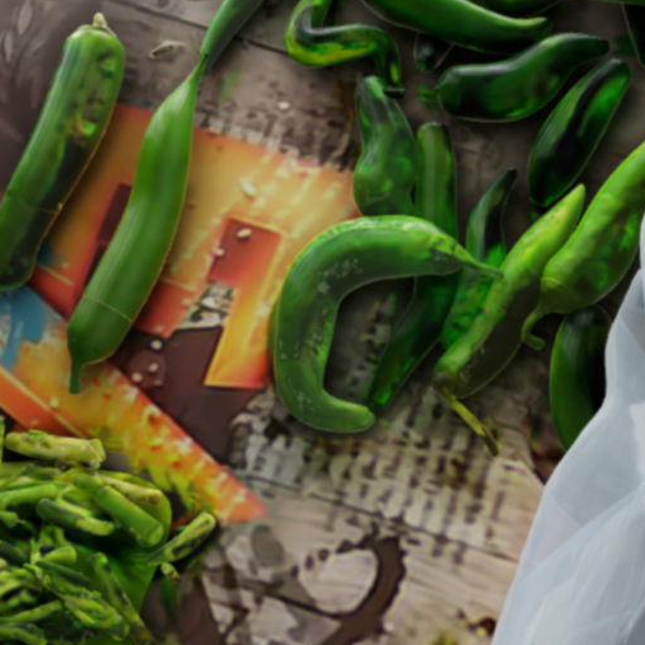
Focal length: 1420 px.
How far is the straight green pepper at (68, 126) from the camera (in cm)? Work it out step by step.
True span: about 12.7 cm
Edges: (2, 290), (109, 28)
Apparent span = sqrt((109 - 2)^2 + (290 - 28)^2) = 283 px
Depth = focal length * true span / apparent span = 1420 * 12.7 / 283 = 63.7 cm
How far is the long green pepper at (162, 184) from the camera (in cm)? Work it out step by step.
True span: about 2.3 cm
Edges: (135, 174), (185, 193)
Apparent span = sqrt((185 - 135)^2 + (193 - 174)^2) = 53 px
Depth = focal length * true span / apparent span = 1420 * 2.3 / 53 = 61.6 cm
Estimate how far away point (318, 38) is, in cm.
64.2
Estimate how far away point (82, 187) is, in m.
0.642
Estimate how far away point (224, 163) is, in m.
0.648
